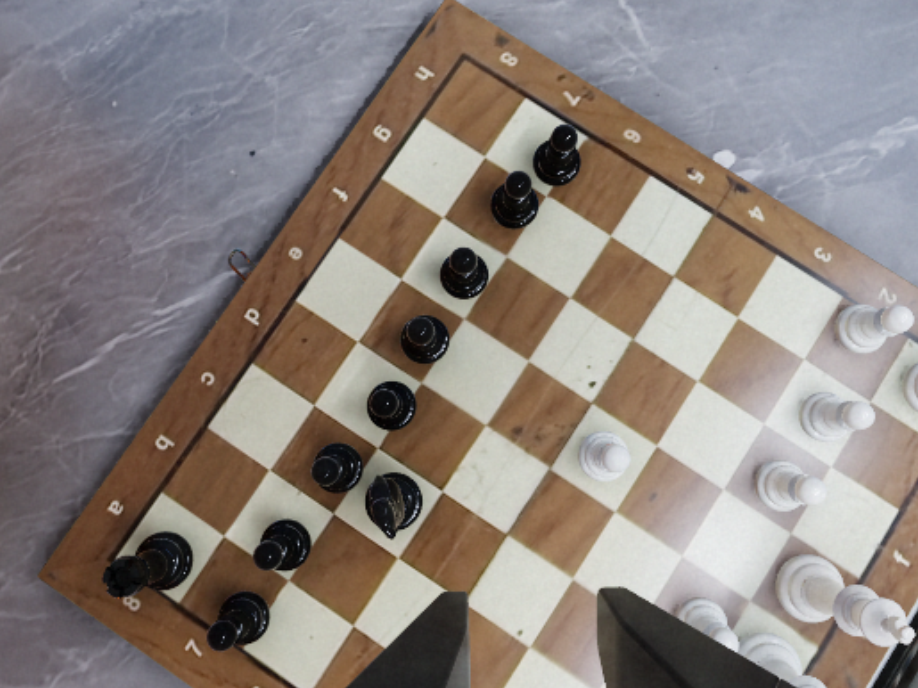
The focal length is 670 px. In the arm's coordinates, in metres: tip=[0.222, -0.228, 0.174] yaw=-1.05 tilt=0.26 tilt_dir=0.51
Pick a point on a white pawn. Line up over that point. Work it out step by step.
White pawn: at (778, 487)
Going straight down, the gripper lands at: (500, 524)
Gap right in the picture ≈ 0.086 m
Gap up in the picture ≈ 0.009 m
Picture right, in the arm's axes = (cos(yaw), sin(yaw)) = (cos(-1.05), sin(-1.05)) = (0.498, -0.867)
Picture up, in the arm's axes = (-sin(yaw), cos(yaw)) = (0.867, 0.498)
Move = gap right * picture right + gap up * picture up = 0.086 * (0.498, -0.867) + 0.009 * (0.867, 0.498) = (0.051, -0.070) m
Target = tip + move = (0.222, -0.228) + (0.051, -0.070) = (0.273, -0.298) m
Distance to move = sqrt(0.051^2 + (-0.070)^2) = 0.087 m
Lined up to begin with (within 0.02 m)? 0.087 >= 0.02, so no
